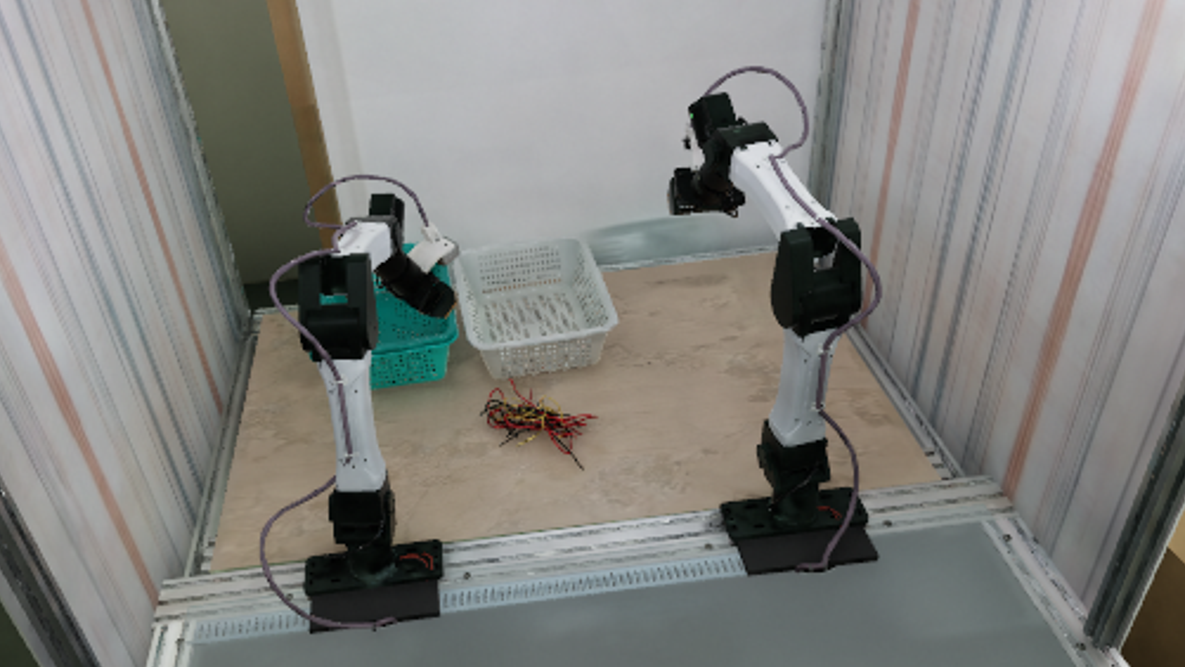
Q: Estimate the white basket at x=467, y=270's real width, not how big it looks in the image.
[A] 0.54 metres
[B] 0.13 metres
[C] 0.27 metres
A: [C]
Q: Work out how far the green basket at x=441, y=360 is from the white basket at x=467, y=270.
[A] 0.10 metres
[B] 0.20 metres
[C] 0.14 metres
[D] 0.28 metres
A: [D]
